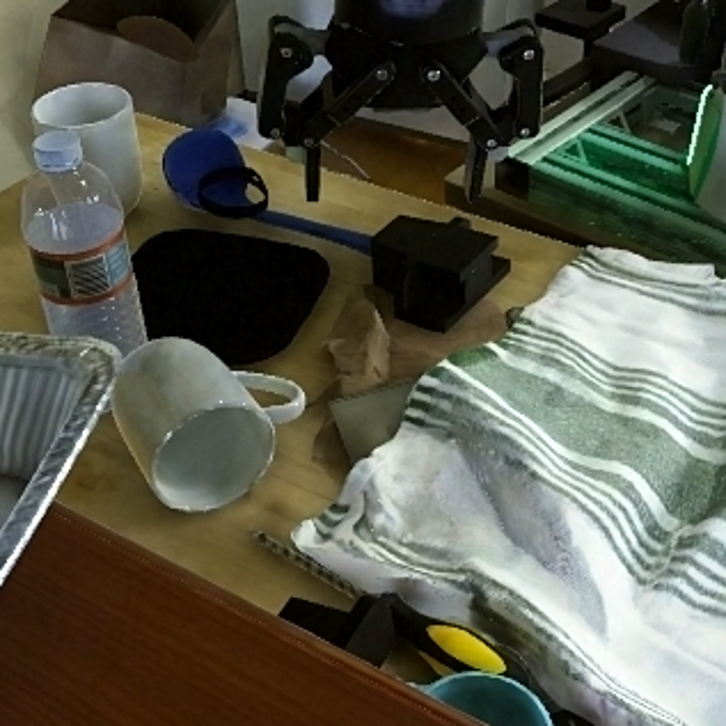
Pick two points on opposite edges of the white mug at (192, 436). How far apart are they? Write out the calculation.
True size: about 9.3 cm
Opposite edges: (165, 503), (222, 364)
Size in pixels = sqrt((222 - 165)^2 + (503 - 364)^2) = 150 px
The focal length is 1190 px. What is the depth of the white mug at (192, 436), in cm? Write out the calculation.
Depth = focal length * true size / size in pixels = 1190 * 9.3 / 150 = 73.8 cm
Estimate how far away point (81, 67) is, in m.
2.474
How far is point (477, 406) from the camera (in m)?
0.752
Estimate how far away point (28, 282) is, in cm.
95.8
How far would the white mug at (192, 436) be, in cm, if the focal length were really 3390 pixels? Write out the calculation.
Depth = focal length * true size / size in pixels = 3390 * 9.3 / 150 = 210.2 cm
